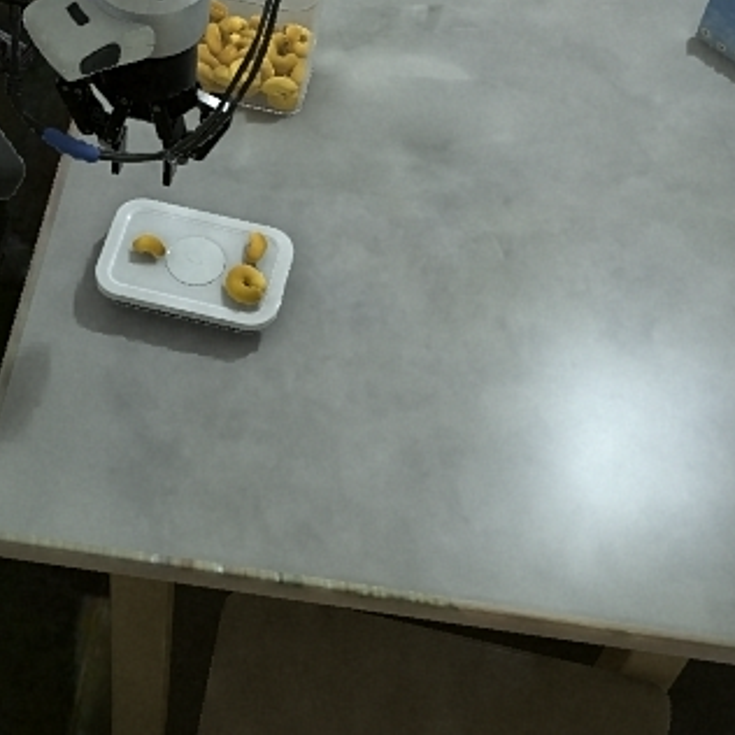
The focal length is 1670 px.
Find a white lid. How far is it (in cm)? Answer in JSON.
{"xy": [166, 291], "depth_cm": 142.7}
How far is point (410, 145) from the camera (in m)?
1.60
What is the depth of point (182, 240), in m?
1.46
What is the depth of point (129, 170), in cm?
154.2
